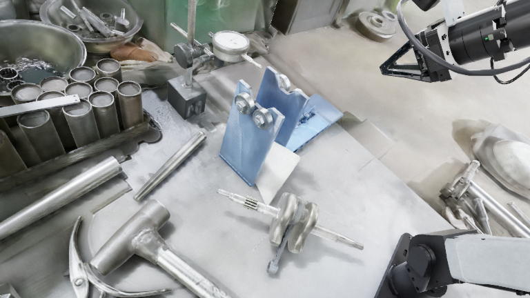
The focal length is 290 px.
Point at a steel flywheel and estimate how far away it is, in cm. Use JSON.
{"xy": [376, 27], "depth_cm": 108.4}
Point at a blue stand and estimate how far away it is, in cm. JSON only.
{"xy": [266, 125], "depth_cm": 42.5}
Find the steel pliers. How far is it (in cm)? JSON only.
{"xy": [82, 287], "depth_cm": 38.1}
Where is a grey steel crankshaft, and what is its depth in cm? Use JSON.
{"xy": [301, 219], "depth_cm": 45.2}
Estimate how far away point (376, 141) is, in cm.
75.3
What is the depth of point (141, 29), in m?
0.731
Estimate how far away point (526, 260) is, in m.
0.312
